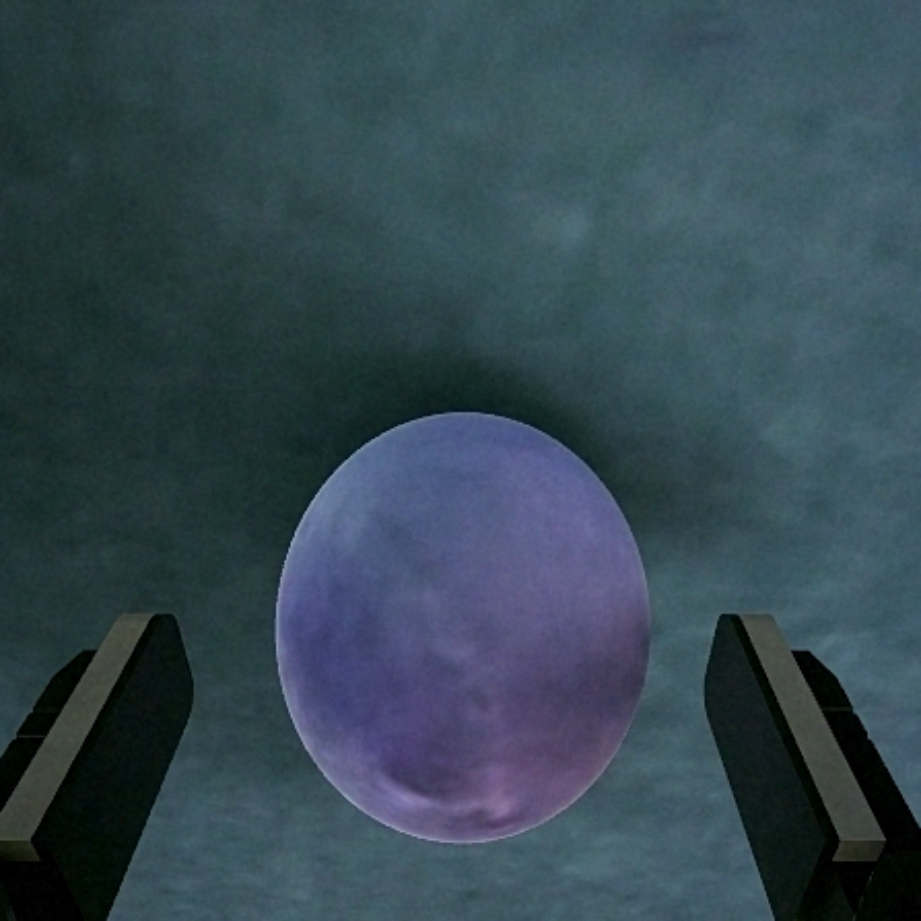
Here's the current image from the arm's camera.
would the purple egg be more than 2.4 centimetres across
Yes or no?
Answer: Yes
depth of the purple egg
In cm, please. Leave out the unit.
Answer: 8.7
